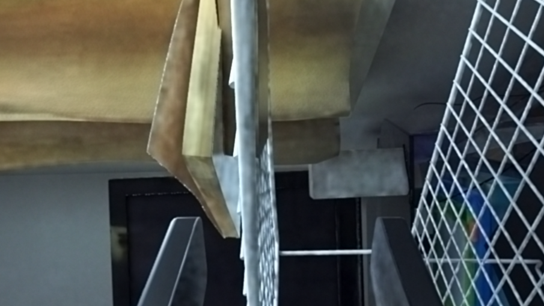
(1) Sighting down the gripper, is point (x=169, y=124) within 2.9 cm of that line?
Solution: no
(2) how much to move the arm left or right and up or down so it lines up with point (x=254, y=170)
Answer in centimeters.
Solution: left by 1.1 cm, up by 0.3 cm
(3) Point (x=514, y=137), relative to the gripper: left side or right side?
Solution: right
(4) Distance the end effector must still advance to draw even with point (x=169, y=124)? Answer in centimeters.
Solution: about 6.9 cm
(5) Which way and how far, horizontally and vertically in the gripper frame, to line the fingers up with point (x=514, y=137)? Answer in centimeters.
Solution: right by 17.0 cm, down by 6.3 cm
